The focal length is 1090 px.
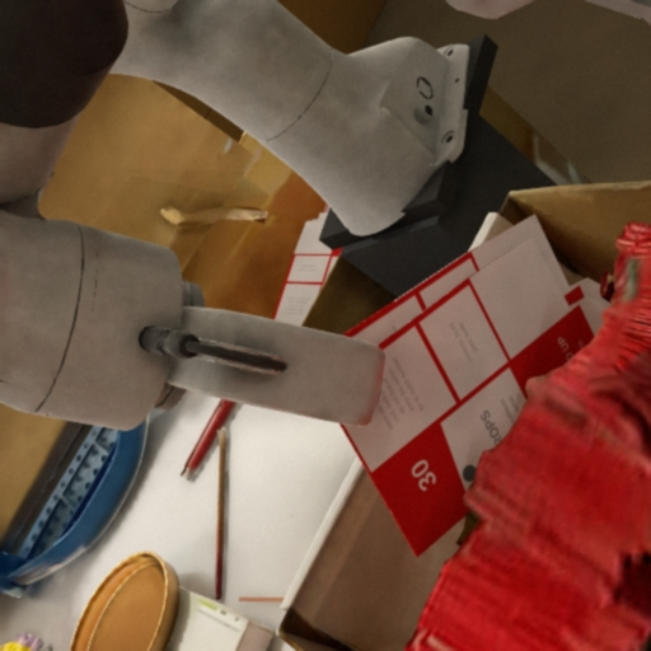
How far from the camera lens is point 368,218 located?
1048mm

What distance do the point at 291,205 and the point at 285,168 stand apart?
5.5 centimetres

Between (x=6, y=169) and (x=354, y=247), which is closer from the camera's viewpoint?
(x=6, y=169)

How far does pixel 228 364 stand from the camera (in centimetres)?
42.1

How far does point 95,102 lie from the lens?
3.990 feet

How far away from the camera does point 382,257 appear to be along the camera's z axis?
3.612 ft

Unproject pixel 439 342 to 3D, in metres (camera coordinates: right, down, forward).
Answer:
(0.061, 0.009, 0.585)

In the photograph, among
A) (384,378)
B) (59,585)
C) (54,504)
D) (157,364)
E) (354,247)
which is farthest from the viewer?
(54,504)

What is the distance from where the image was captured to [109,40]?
1.496 ft

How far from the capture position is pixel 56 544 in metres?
1.178

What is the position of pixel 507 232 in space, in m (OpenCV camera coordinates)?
(0.101, -0.052, 0.603)

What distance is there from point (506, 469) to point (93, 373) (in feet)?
0.668

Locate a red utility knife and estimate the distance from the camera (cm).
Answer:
[216,424], 110.9 cm

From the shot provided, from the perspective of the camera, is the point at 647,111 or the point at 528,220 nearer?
the point at 528,220

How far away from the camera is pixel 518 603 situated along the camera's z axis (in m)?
0.481

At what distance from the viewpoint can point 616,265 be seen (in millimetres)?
543

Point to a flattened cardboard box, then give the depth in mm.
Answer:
[416, 303], 579 mm

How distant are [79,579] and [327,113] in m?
0.575

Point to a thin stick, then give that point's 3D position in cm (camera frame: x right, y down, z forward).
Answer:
(224,452), at (-10.0, 12.5, 108.2)

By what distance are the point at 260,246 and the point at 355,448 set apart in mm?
1043
